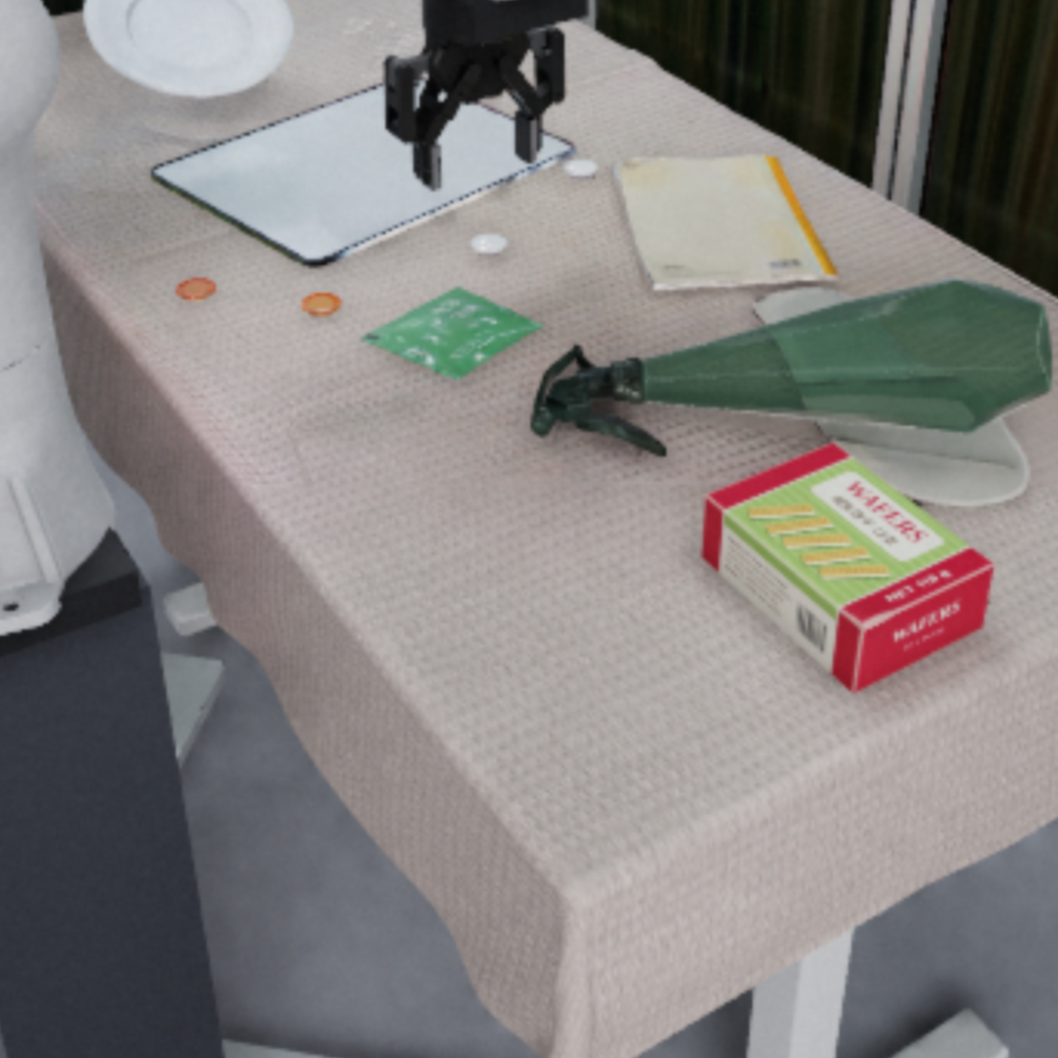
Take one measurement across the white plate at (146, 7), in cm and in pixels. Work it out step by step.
Actual span ≈ 18.4 cm
Edge pixels: (84, 21), (293, 21)
Apparent span = 293 - 84 = 209 px
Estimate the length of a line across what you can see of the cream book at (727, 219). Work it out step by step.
Actual span ≈ 14.7 cm
Edge pixels: (629, 224), (807, 215)
Apparent span = √((807 - 629)² + (224 - 215)²) = 178 px
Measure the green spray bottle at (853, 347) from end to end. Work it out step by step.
Actual span ≈ 21.2 cm
Edge pixels: (725, 337), (1051, 363)
Apparent span = √((1051 - 725)² + (363 - 337)²) = 327 px
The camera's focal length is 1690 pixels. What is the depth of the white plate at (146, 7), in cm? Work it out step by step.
Distance from the camera = focal length × actual span / apparent span = 1690 × 18.4 / 209 = 148.8 cm
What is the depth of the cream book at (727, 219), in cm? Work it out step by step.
Distance from the camera = focal length × actual span / apparent span = 1690 × 14.7 / 178 = 139.6 cm
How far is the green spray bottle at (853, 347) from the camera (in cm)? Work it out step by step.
Distance from the camera = focal length × actual span / apparent span = 1690 × 21.2 / 327 = 109.6 cm
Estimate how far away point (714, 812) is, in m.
0.852
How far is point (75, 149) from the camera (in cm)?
147.9
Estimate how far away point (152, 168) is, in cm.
143.7
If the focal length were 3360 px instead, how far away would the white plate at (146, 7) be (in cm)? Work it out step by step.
Distance from the camera = focal length × actual span / apparent span = 3360 × 18.4 / 209 = 295.8 cm
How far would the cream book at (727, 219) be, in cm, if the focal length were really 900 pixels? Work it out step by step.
Distance from the camera = focal length × actual span / apparent span = 900 × 14.7 / 178 = 74.3 cm
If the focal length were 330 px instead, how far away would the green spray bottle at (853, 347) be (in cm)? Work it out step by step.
Distance from the camera = focal length × actual span / apparent span = 330 × 21.2 / 327 = 21.4 cm
